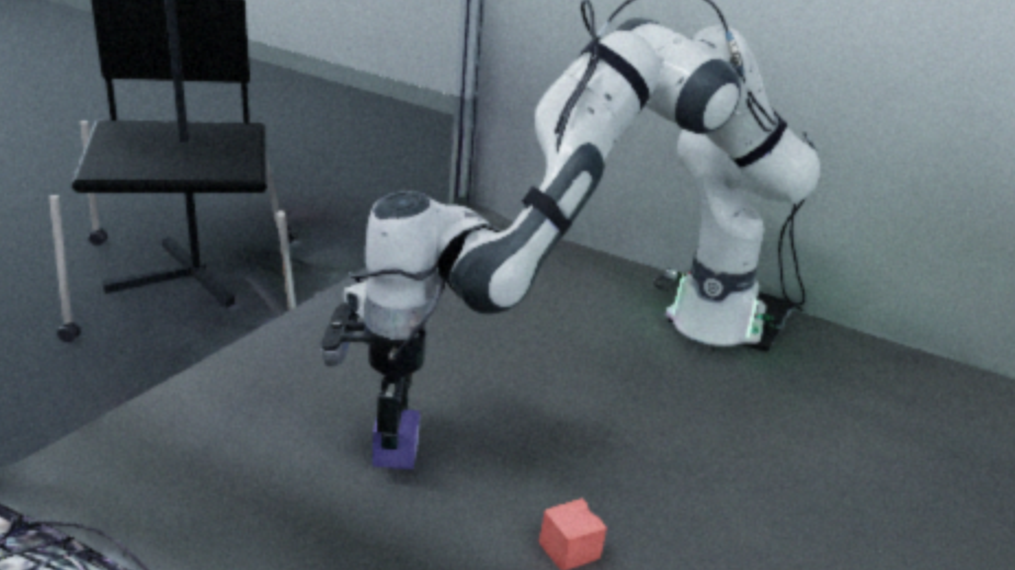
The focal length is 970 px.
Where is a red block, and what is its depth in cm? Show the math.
Position in the image: (575, 531)
Opposite edges: (541, 544), (603, 524)
Span in pixels = sqrt((603 - 541)^2 + (544 - 524)^2) = 65 px
Physical span ≈ 9.0 cm
Depth = focal length * physical span / span in pixels = 970 * 9.0 / 65 = 134.3 cm
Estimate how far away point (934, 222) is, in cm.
176.7
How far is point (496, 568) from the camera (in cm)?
124.0
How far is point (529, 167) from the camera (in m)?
2.090
